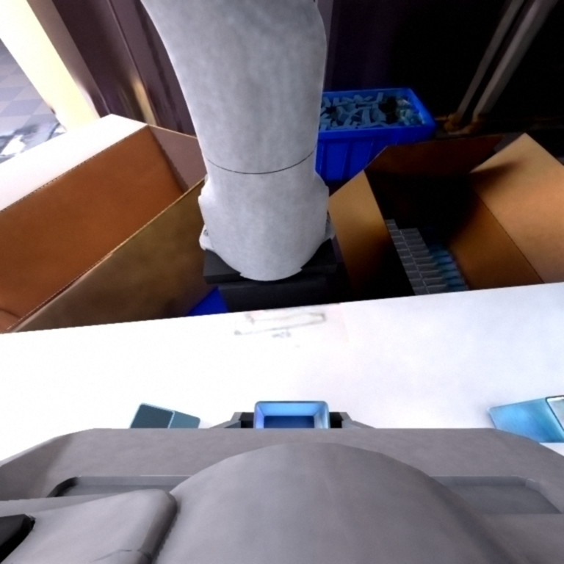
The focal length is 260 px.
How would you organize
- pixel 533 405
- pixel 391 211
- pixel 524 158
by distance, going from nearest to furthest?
pixel 533 405 → pixel 524 158 → pixel 391 211

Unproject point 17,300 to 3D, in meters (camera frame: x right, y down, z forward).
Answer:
(-0.680, 0.048, 0.661)

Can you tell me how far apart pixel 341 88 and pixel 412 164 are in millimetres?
1170

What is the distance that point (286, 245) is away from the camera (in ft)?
0.954

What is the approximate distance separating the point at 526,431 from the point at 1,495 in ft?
1.040

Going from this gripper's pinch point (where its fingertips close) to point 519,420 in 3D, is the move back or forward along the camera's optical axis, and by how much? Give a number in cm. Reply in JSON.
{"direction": "forward", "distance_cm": 5.3}

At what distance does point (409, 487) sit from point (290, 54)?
0.668 feet

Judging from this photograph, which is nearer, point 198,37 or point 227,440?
point 227,440

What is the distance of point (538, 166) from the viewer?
711mm

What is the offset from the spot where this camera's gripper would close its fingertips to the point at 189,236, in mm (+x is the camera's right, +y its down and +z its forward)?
(-222, -198, 437)

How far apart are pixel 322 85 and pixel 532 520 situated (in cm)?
24.7

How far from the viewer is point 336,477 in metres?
0.037

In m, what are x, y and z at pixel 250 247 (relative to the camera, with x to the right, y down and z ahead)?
(-0.035, -0.039, 0.288)

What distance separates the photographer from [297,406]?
0.156 metres

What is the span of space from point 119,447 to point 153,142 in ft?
2.840

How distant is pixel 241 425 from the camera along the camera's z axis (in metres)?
0.146

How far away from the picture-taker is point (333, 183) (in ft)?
4.788

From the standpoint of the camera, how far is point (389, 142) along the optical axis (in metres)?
1.304

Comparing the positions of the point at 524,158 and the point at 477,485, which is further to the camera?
the point at 524,158

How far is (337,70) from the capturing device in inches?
60.20

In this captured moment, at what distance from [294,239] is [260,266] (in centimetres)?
5.2

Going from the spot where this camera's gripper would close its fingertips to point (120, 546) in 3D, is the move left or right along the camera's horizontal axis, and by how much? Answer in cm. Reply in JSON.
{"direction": "left", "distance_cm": 2.4}

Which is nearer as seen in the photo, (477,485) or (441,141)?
(477,485)

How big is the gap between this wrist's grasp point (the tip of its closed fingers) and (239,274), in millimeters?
199

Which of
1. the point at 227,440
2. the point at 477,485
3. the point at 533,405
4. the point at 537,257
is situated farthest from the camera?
the point at 537,257

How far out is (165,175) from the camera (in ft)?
2.718

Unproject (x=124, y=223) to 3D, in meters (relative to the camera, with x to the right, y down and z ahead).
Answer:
(-0.486, -0.180, 0.794)
